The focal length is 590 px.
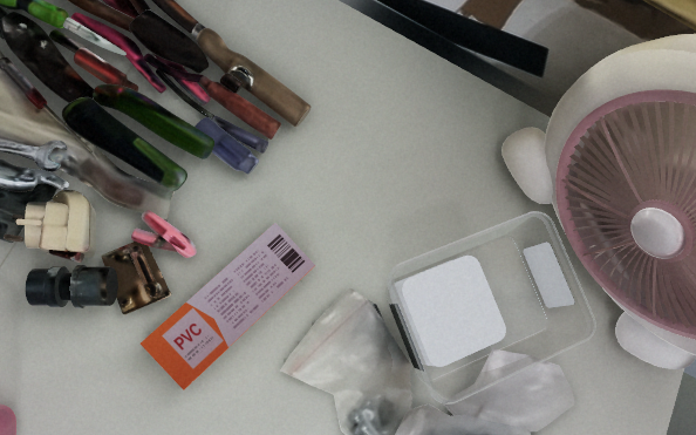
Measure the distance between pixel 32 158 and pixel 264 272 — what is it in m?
0.21

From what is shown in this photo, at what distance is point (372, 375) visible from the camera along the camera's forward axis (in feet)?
1.68

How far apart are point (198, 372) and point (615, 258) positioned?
0.38m

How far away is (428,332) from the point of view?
49.4 centimetres

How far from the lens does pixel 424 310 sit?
1.630 feet

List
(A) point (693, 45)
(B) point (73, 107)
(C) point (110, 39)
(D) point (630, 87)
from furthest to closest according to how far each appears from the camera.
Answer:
(C) point (110, 39)
(B) point (73, 107)
(D) point (630, 87)
(A) point (693, 45)

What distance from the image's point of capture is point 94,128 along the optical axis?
0.49 meters

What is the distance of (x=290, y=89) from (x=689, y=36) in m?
0.32

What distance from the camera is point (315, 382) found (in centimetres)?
50.5

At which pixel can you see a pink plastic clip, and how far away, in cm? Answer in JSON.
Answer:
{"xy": [161, 228], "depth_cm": 49.3}

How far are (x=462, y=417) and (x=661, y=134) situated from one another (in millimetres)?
278

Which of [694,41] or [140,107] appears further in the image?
[140,107]

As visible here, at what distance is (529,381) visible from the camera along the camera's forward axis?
509mm

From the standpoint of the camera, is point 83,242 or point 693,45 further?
point 83,242

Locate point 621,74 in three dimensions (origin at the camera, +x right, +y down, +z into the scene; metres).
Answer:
(0.204, -0.107, 0.443)

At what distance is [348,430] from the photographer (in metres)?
0.50

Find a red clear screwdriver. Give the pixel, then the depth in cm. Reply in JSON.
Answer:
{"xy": [13, 73], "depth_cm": 49.1}

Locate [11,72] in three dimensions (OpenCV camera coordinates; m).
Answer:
(-0.276, -0.119, 0.491)

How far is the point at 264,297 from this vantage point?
19.24 inches
